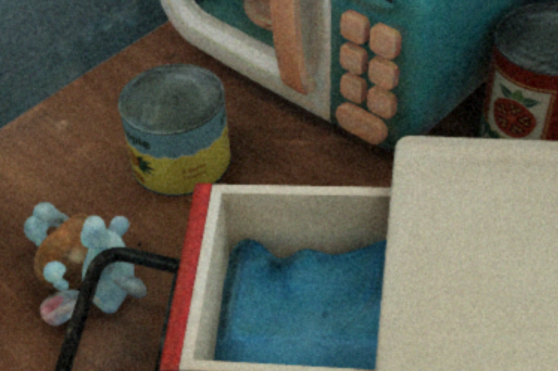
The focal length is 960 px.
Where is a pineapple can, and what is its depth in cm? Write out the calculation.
Position in the image: (163, 116)
Edges: (168, 64), (181, 196)
Size in the image = √((181 − 168)² + (196 − 64)²) = 133 px
Actual size ≈ 8.3 cm
Depth = focal length × actual size ÷ size in the image = 960 × 8.3 ÷ 133 = 59.9 cm
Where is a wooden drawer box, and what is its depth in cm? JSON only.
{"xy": [515, 304], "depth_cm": 39.0}
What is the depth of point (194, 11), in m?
0.656
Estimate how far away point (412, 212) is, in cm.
42.9
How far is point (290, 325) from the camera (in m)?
0.472
